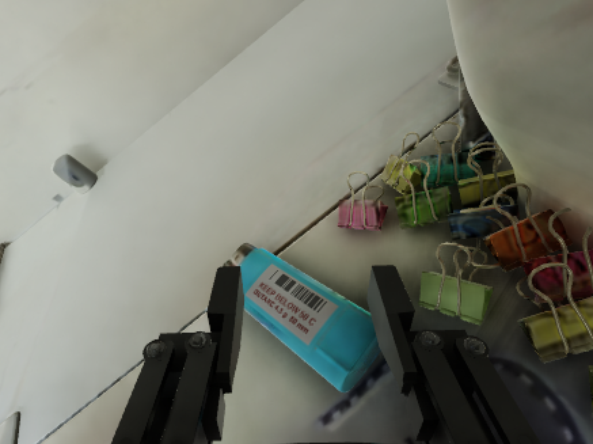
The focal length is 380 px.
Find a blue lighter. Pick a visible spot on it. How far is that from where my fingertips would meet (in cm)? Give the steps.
Where the fingertips would meet: at (306, 289), depth ≈ 12.2 cm
Blue lighter: at (304, 317), depth ≈ 13.5 cm
Forward = object depth − fingertip depth = 13.5 − 12.2 = 1.3 cm
Right of the fingertips ≈ 0.1 cm
Down from the fingertips ≈ 1.2 cm
Straight-line distance = √(forward² + right² + down²) = √(1.3² + 0.1² + 1.2²) = 1.8 cm
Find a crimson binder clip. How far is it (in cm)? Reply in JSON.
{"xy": [590, 264], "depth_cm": 10.1}
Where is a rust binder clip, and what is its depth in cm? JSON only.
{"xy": [512, 243], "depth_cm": 11.2}
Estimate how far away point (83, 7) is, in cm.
28.9
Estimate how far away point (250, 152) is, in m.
0.241
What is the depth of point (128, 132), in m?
0.352
